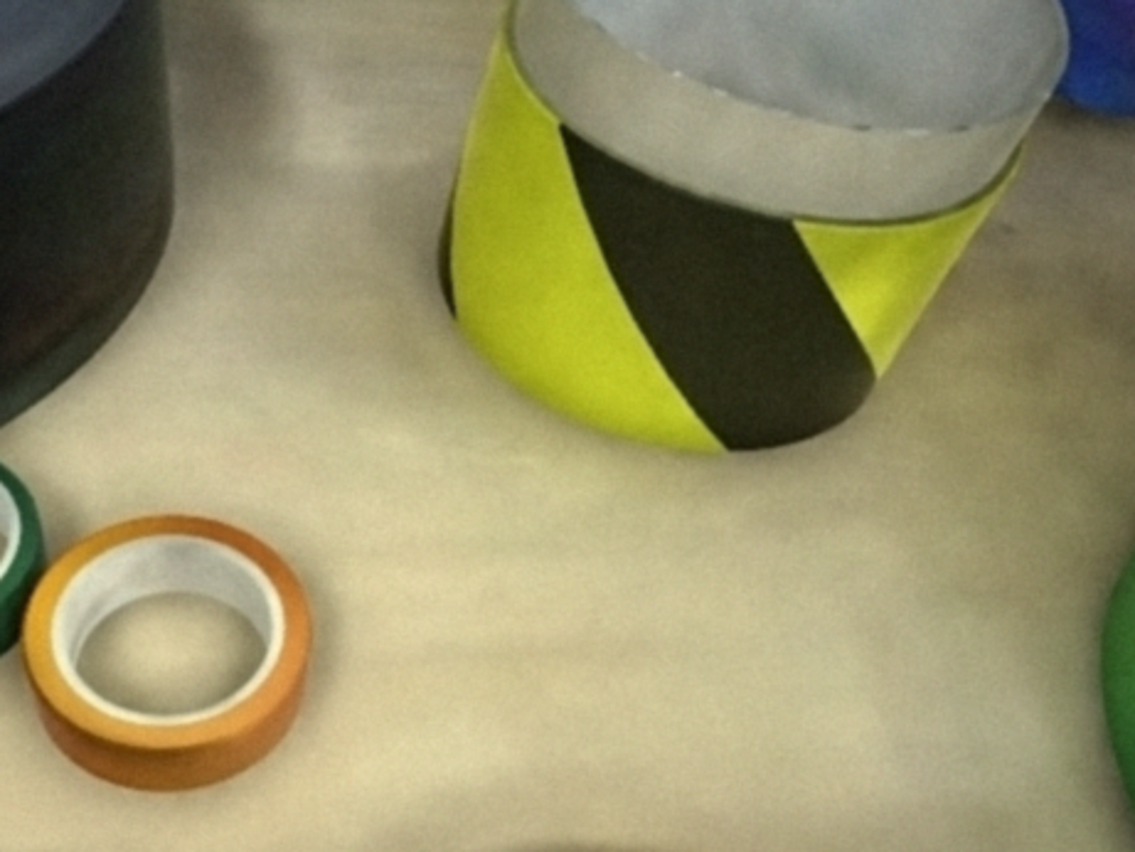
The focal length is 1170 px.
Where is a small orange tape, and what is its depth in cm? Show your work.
Location: (262, 725)
Edge pixels: (22, 653), (309, 653)
Size in pixels = 309 - 22 = 287 px
Real size ≈ 3.4 cm
Depth = focal length × real size / size in pixels = 1170 × 3.4 / 287 = 13.9 cm
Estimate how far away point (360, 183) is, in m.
0.218
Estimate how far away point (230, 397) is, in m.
0.182
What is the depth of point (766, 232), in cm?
15.6
